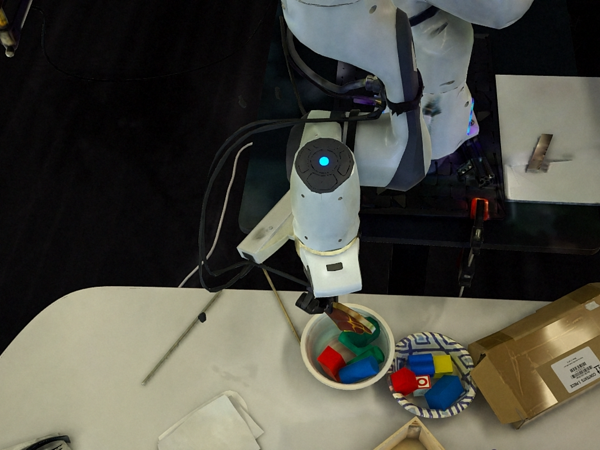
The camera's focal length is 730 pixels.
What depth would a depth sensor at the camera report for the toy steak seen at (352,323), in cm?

about 113 centimeters

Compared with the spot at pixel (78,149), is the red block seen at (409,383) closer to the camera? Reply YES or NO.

YES

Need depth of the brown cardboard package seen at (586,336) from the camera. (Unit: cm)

about 120 centimeters

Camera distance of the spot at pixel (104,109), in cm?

about 265 centimeters

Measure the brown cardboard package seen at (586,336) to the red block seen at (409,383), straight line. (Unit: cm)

about 31 centimeters

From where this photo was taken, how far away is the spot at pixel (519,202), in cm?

about 125 centimeters

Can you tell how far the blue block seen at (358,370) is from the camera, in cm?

about 117 centimeters

